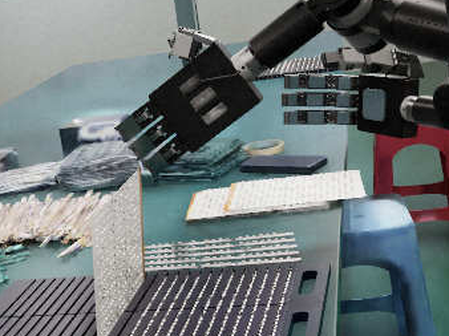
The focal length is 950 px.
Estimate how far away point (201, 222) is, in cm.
158.9
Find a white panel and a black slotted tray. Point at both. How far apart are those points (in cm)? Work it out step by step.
White panel: at (339, 189), depth ~ 159.5 cm
Black slotted tray: at (312, 314), depth ~ 111.4 cm
Gap across the image ~ 18.6 cm
Depth gap = 159.5 - 111.4 = 48.1 cm
Distance = sqrt(gap across the image**2 + depth gap**2) = sqrt(18.6**2 + 48.1**2) = 51.6 cm
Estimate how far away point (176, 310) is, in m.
1.20
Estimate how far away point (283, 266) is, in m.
1.28
